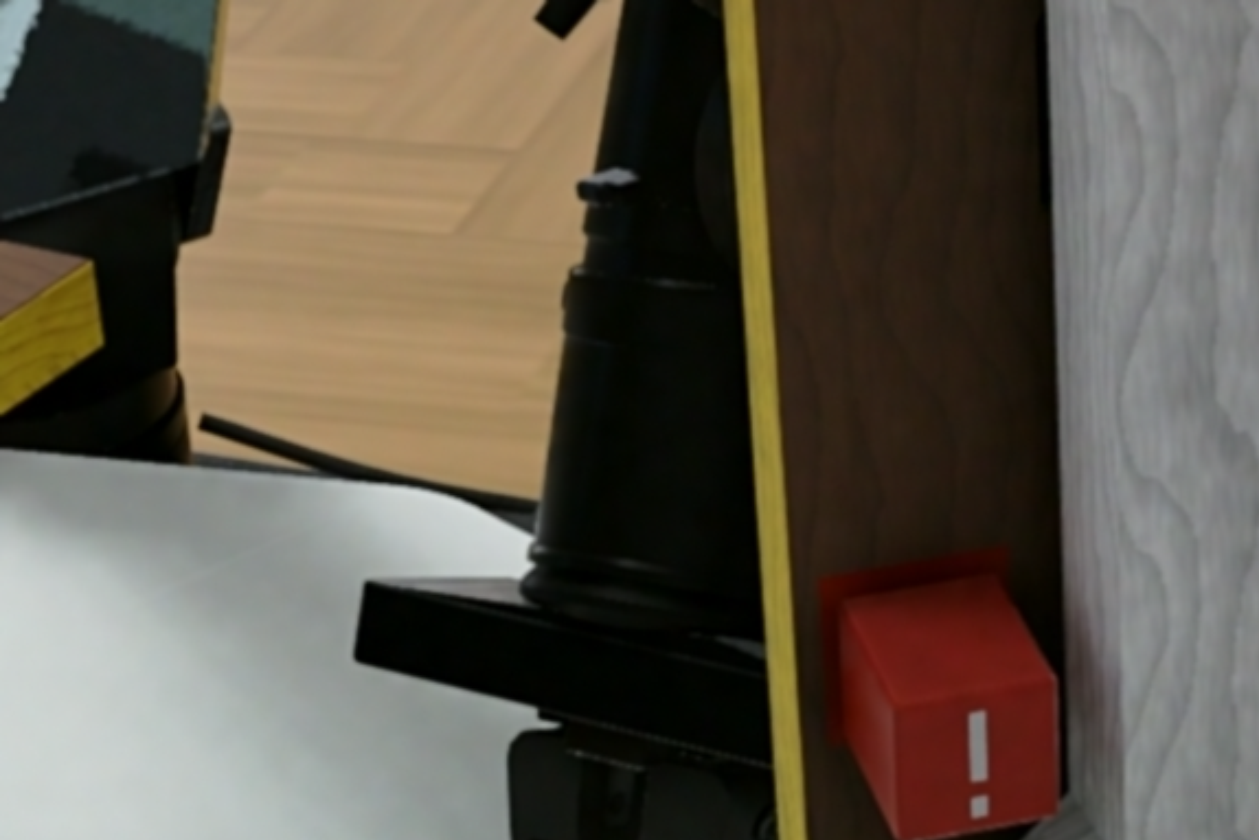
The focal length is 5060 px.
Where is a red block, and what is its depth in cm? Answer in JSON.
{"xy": [915, 716], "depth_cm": 64.4}
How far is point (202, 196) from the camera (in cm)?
120.8
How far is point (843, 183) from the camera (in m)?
0.638
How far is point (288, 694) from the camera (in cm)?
108.0
